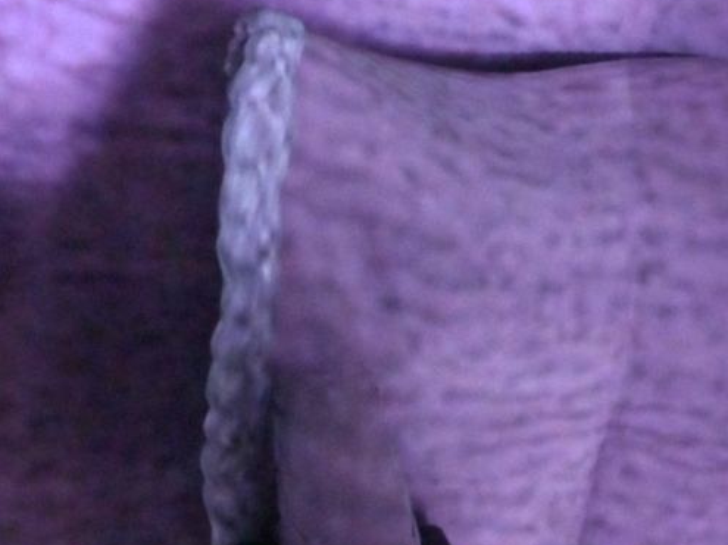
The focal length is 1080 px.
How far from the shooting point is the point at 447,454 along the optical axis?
94 mm

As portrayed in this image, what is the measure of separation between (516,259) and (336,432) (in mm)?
24

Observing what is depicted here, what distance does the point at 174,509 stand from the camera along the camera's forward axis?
0.12m

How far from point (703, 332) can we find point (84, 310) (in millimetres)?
63

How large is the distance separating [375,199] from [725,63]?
1.77 inches

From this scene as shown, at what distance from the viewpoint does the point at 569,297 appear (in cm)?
9.7

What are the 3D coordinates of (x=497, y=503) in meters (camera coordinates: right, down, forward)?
(0.012, 0.021, 0.099)

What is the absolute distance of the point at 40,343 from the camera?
114 millimetres

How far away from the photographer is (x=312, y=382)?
0.271 feet

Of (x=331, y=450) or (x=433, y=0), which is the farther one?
(x=433, y=0)

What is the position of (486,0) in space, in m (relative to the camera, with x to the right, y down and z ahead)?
(0.012, -0.026, 0.102)

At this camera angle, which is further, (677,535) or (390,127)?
(677,535)

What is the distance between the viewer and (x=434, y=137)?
89 mm

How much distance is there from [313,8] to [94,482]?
56 millimetres

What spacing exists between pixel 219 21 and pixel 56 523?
0.06 meters

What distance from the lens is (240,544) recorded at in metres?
0.09

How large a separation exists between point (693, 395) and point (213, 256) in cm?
5.2

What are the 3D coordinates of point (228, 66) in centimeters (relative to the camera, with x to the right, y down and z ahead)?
(-1.2, -1.8, 9.2)

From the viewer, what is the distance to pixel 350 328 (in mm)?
85

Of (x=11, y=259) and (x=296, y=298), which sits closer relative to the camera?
(x=296, y=298)

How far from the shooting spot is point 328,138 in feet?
0.27
